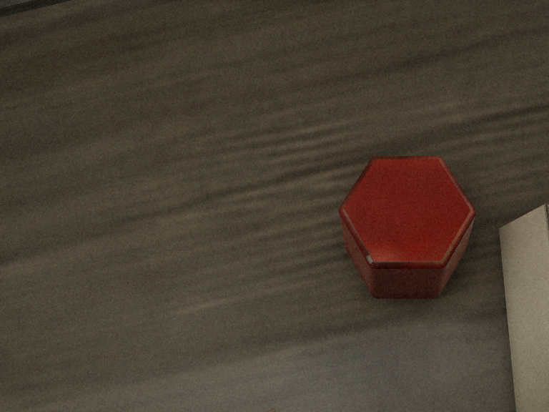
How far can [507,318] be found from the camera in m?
0.263

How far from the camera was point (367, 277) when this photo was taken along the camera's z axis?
0.849 ft

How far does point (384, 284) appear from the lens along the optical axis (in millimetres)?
253

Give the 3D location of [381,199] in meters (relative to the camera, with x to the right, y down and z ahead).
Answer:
(0.035, -0.002, 0.243)

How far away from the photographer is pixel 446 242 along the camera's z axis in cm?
23.5

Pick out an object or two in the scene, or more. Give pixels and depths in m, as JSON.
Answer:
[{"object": "red hexagonal prism", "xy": [407, 213], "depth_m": 0.240}]

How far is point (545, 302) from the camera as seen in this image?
0.245 meters

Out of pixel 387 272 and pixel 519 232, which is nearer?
pixel 387 272

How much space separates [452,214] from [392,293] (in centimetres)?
4.1

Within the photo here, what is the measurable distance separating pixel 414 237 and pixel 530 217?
4.9 cm

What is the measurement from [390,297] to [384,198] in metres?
0.044

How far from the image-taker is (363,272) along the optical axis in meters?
0.262

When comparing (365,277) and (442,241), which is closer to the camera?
(442,241)

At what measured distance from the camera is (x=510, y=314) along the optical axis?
26.2 centimetres

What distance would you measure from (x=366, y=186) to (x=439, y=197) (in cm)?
2.4

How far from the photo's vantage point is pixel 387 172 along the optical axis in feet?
0.808

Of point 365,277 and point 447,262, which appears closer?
point 447,262

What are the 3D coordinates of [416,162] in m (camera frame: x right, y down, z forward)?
(0.046, -0.014, 0.246)
